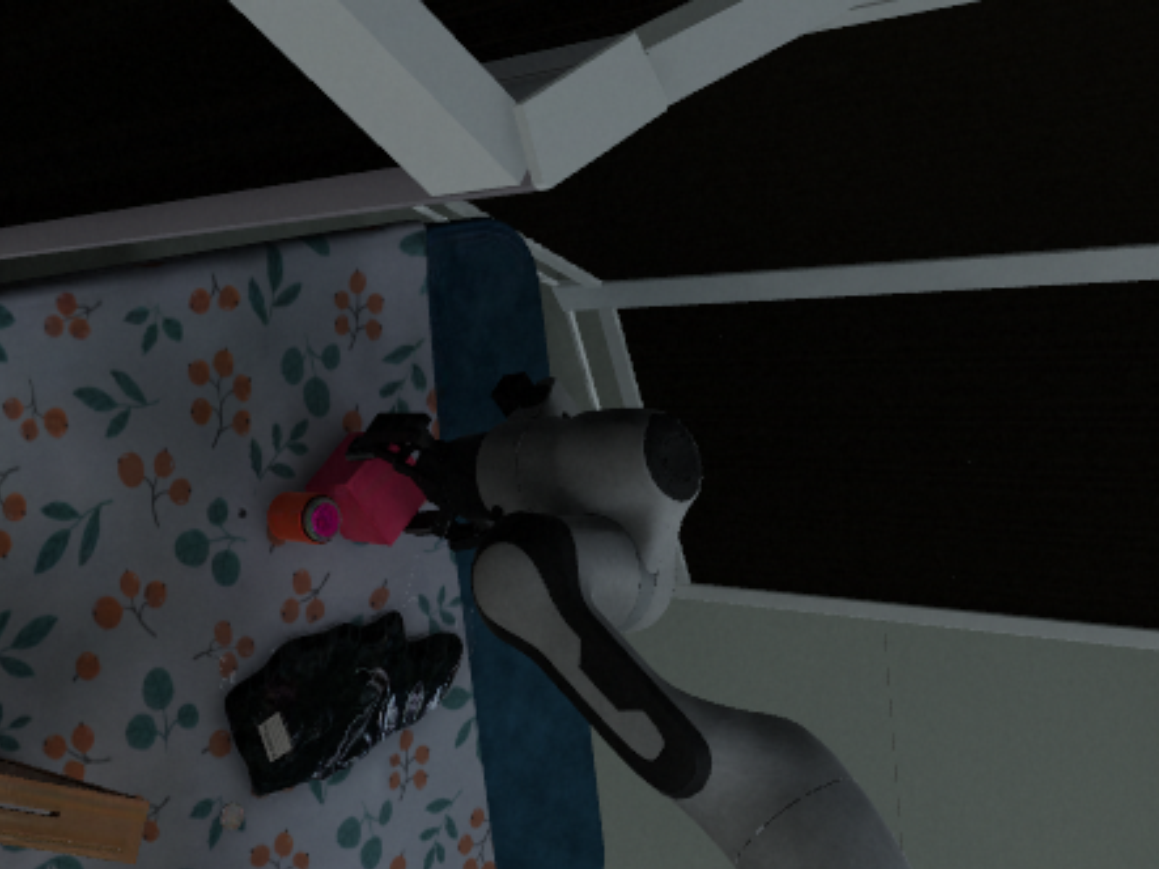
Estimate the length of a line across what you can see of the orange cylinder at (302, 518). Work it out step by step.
Physical size: about 7.0 cm
Endpoints: (266, 518), (342, 518)
Size in pixels = 342 - 266 = 76 px
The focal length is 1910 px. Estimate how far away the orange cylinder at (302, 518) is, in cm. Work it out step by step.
Depth = focal length * physical size / size in pixels = 1910 * 7.0 / 76 = 175.9 cm
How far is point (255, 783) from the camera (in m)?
1.704
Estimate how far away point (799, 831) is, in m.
1.354
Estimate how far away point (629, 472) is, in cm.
145.8
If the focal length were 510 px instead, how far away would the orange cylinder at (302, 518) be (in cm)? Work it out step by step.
Depth = focal length * physical size / size in pixels = 510 * 7.0 / 76 = 47.0 cm
